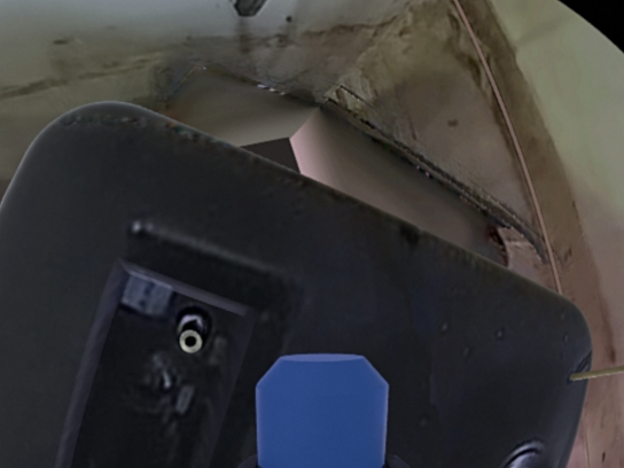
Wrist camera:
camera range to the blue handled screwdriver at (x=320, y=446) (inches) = 3.0
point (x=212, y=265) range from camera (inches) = 5.4
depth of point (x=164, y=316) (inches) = 5.7
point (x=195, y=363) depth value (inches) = 5.7
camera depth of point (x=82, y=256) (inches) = 4.8
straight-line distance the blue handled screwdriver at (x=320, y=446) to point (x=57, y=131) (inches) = 4.9
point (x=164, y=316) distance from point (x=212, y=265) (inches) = 1.1
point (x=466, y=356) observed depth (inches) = 6.5
